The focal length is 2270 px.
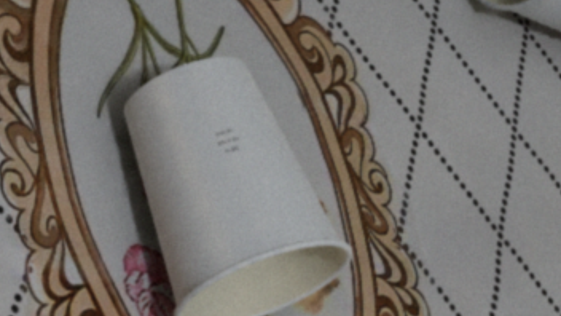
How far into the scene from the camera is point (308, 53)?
3.308 feet

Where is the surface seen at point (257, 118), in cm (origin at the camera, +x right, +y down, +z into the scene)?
(-0.9, -1.5, 87.9)

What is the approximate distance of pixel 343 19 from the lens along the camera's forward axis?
3.394 ft

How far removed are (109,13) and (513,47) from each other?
0.257 m

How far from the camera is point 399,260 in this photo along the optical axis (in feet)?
3.262

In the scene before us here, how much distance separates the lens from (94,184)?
891mm

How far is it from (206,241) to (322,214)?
0.049 metres

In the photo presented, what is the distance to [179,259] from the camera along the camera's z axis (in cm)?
86.3

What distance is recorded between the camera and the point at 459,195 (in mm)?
1039

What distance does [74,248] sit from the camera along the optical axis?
870 millimetres

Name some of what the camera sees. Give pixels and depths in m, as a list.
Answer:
- white paper cup (190, 125): 0.871 m

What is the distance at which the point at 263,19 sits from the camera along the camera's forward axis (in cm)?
99.8

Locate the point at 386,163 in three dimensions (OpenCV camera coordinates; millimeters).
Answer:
(47, 3, 1014)
